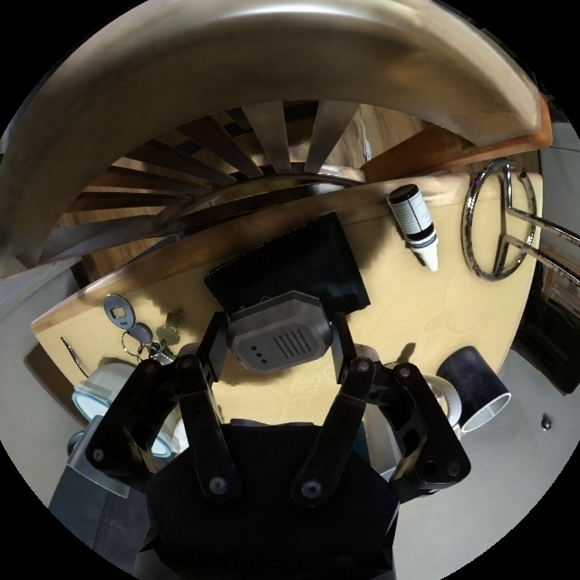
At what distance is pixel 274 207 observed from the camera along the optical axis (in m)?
0.172

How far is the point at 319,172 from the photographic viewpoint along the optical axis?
0.330 metres

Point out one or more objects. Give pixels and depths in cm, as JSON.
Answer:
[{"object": "keys", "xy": [164, 352], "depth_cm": 22.5}, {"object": "chair", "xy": [207, 66], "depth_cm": 5.1}, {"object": "metal paper towel holder", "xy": [468, 213], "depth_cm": 14.7}]

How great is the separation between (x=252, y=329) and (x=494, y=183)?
0.253 metres

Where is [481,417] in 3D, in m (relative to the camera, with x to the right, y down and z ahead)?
(0.260, 0.173, 0.191)

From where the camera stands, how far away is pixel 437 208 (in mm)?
155

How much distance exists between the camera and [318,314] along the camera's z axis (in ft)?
0.376

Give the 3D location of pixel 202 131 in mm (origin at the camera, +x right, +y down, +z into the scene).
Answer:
(-57, -103, 114)

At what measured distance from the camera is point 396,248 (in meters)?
0.173

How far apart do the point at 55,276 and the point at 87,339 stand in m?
1.144

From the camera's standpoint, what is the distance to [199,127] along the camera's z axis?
0.106 m

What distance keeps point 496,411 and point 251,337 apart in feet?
1.084

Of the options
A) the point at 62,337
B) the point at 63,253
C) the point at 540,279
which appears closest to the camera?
the point at 63,253

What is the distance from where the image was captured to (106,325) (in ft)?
0.714

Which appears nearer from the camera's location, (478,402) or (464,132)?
(464,132)

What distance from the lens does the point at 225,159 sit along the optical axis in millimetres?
193

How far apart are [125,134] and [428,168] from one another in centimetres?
23.0

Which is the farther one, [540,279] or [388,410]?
[540,279]
